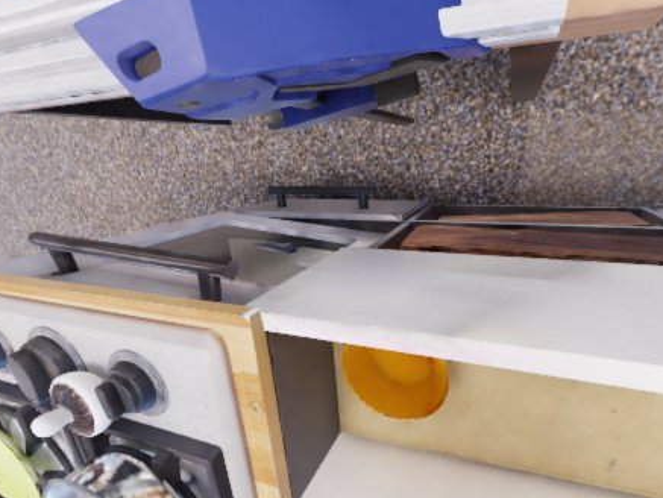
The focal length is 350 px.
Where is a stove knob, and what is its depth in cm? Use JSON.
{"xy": [43, 353], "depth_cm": 23.3}
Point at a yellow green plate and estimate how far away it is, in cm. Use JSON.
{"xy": [6, 465], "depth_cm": 29.5}
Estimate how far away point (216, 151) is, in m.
0.790
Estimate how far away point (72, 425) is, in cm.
22.6
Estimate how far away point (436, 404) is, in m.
0.252
